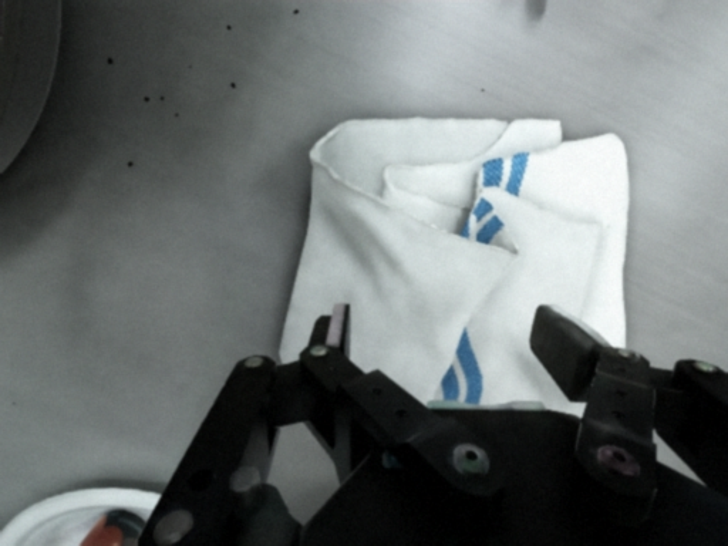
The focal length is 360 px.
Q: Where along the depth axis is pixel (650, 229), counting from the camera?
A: The camera is 8.4 inches from pixel (650, 229).
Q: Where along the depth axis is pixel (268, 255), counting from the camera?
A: The camera is 8.7 inches from pixel (268, 255).
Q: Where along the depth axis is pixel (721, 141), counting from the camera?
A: The camera is 7.9 inches from pixel (721, 141).
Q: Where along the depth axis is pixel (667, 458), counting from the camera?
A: The camera is 10.2 inches from pixel (667, 458).
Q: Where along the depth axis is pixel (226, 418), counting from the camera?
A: The camera is 3.3 inches from pixel (226, 418).
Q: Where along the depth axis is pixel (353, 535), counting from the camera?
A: The camera is 2.4 inches from pixel (353, 535).
